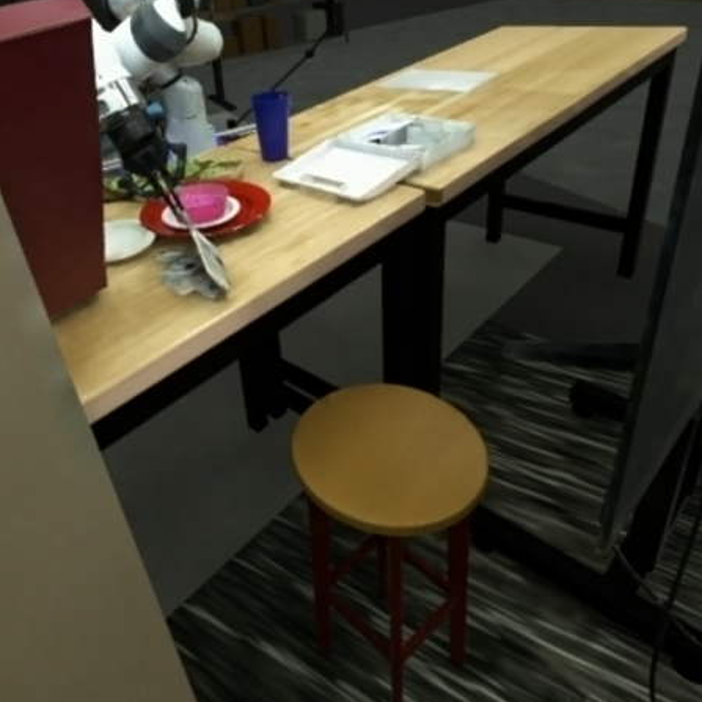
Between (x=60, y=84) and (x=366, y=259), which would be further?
(x=366, y=259)

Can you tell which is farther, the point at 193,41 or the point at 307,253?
the point at 193,41

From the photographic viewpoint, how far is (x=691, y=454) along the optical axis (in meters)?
1.704

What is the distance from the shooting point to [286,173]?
1306 mm

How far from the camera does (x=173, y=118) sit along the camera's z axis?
1599 mm

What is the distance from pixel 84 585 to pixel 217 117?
188.4cm

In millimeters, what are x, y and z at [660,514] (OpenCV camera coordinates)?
(577, 290, 1507)

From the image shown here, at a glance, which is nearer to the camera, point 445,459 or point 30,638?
point 30,638

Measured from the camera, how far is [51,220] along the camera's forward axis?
0.752m

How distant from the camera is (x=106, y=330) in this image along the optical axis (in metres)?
0.870

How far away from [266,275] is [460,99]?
3.290 feet

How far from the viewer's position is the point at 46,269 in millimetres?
797

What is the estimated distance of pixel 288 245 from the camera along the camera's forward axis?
106.4 centimetres

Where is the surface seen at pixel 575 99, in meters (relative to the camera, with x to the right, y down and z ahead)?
(0.541, -0.643, 1.631)

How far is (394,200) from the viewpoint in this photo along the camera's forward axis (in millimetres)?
1197

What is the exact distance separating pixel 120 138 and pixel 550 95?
48.31 inches

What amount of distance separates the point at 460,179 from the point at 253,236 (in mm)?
456
